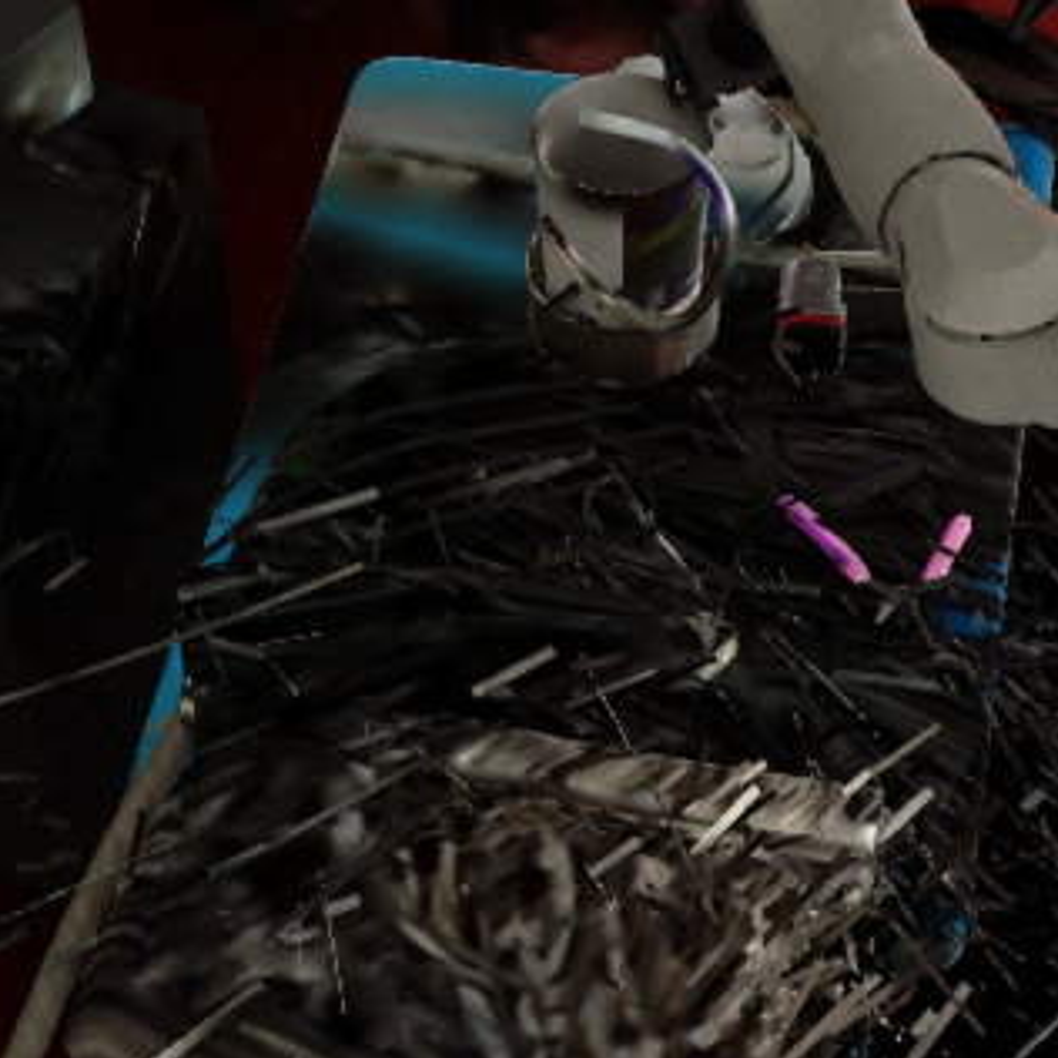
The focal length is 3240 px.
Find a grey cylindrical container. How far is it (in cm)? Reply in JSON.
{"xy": [617, 135], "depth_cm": 252.1}
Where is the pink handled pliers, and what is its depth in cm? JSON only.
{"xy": [805, 517], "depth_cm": 241.2}
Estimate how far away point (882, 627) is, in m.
2.363
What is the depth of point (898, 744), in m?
2.247
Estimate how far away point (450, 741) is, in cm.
215.5
